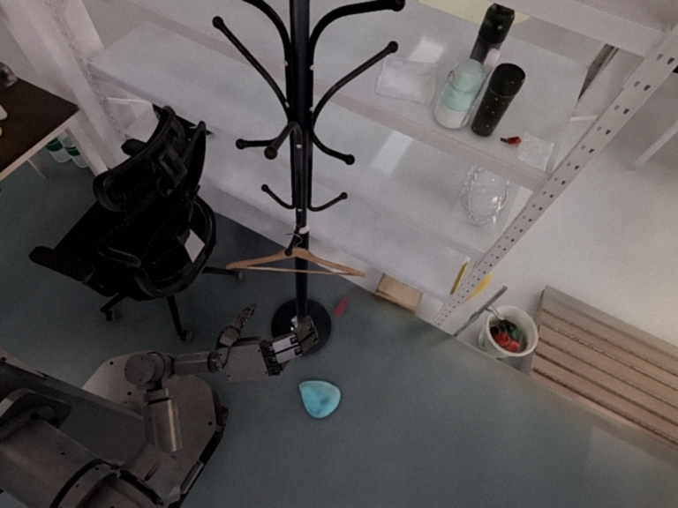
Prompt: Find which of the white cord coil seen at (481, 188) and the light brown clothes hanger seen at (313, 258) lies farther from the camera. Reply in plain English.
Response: Of the pair the white cord coil seen at (481, 188) and the light brown clothes hanger seen at (313, 258), the one farther out is the white cord coil.

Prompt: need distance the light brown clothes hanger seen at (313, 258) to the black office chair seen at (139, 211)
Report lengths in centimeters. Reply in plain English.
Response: The vector from the light brown clothes hanger seen at (313, 258) to the black office chair seen at (139, 211) has a length of 52 centimeters.

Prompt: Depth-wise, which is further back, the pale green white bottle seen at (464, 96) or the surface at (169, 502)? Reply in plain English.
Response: Between the surface at (169, 502) and the pale green white bottle seen at (464, 96), the one that lies farther from the camera is the pale green white bottle seen at (464, 96).

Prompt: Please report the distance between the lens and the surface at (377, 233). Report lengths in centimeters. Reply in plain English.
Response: The surface at (377, 233) has a depth from the camera of 200 centimeters.

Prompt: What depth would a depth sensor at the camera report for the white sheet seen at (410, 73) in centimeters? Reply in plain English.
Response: The white sheet seen at (410, 73) lies at roughly 129 centimeters from the camera.

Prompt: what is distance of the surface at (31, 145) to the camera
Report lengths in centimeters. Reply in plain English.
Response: Relative to the camera, the surface at (31, 145) sits at a depth of 156 centimeters.

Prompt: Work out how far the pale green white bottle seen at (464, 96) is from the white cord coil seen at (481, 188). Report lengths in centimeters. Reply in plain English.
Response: Taking depth into account, the pale green white bottle seen at (464, 96) and the white cord coil seen at (481, 188) are 59 centimeters apart.

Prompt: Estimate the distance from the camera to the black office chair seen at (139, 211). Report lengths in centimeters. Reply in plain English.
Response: Measured from the camera, the black office chair seen at (139, 211) is 116 centimeters away.

